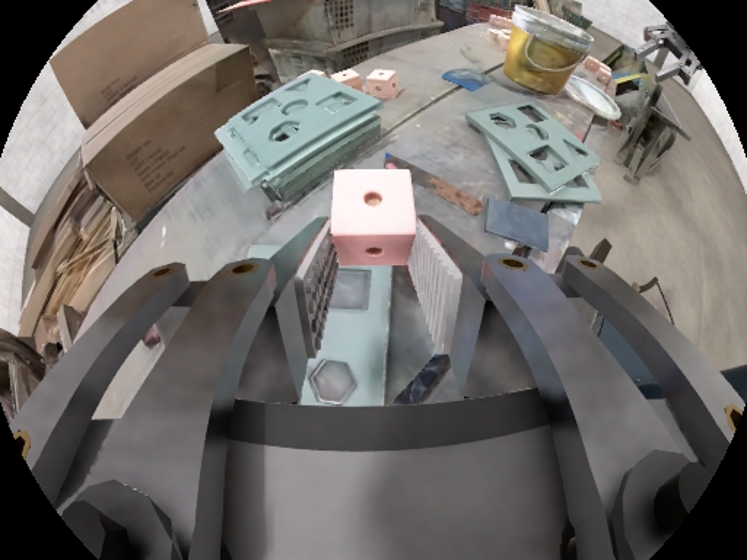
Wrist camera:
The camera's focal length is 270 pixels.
how far left or right do the fingers have to go to be in line with the yellow pot at pixel (542, 67)
In inches, please. Round it.
right 9 in
Tell me whether the green shape board at pixel (560, 139) is left or right of the end effector.
right
How far does the hand have to reach forward to get level with the yellow pot at pixel (542, 67) (inches)? Round it.
10 in
How far forward along the gripper's pointing direction does the green shape board at pixel (560, 139) sit relative to the gripper's fingertips (inches)? Round it.
7 in
